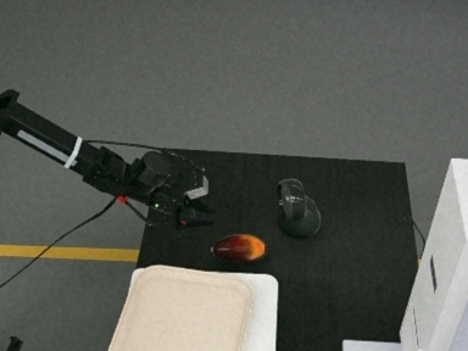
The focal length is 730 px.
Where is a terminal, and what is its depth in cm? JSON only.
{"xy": [451, 332], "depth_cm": 116.5}
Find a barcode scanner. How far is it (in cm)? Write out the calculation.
Position in the image: (305, 219)
Opposite edges: (279, 209), (316, 209)
Span in pixels = 316 - 279 = 37 px
Physical span ~ 8.9 cm
Depth = focal length * physical span / span in pixels = 730 * 8.9 / 37 = 175.6 cm
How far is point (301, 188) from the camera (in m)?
1.66
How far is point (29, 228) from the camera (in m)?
2.94
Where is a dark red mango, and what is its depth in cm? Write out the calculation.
Position in the image: (229, 245)
Opposite edges: (210, 248), (266, 248)
Span in pixels = 266 - 210 = 56 px
Physical span ~ 12.7 cm
Depth = focal length * physical span / span in pixels = 730 * 12.7 / 56 = 165.6 cm
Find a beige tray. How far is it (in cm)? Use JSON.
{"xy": [165, 306], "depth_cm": 146.2}
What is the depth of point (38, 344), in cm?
256.6
